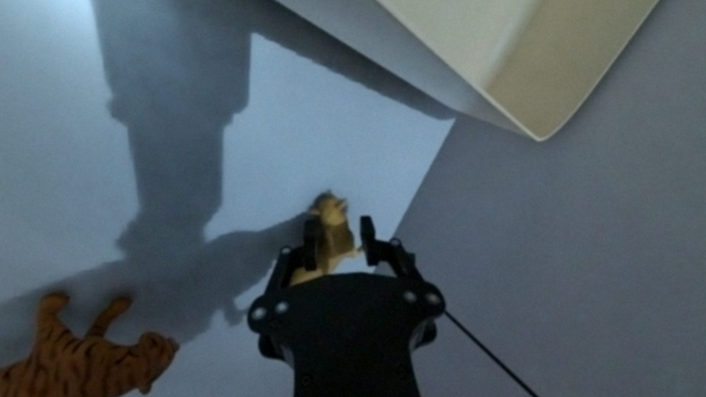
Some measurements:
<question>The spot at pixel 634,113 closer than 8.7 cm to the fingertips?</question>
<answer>No</answer>
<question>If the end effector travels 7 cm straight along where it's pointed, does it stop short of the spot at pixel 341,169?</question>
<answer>No</answer>
